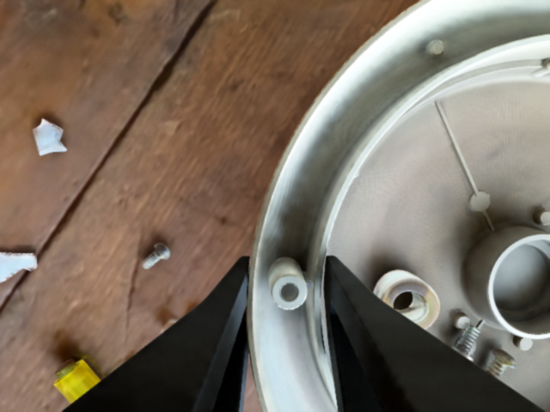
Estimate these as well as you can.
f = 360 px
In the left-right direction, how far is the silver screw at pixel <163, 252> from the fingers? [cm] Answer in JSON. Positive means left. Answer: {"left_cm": 5.6}
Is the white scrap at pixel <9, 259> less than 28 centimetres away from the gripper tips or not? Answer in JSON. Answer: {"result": true}
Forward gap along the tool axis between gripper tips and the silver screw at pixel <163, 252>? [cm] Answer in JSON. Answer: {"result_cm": 4.1}
